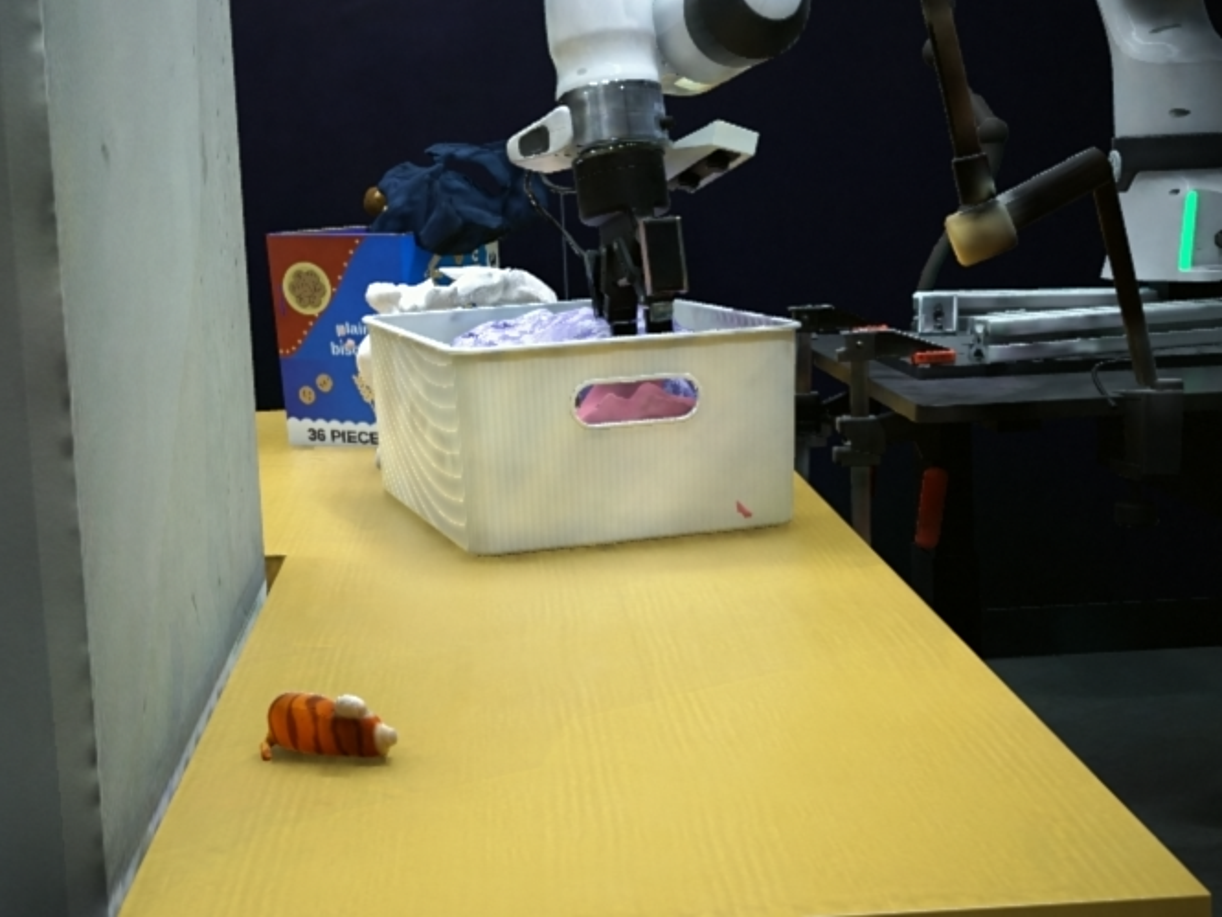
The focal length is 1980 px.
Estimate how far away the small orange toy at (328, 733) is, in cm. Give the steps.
Physical size ≈ 2.9 cm
Edges: (327, 698), (329, 754)
Apparent size = √((329 − 327)² + (754 − 698)²) = 56 px
Distance = focal length × physical size ÷ apparent size = 1980 × 2.9 ÷ 56 = 102.5 cm
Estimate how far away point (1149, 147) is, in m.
1.907
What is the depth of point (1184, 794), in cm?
310.9
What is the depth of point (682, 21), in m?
1.596
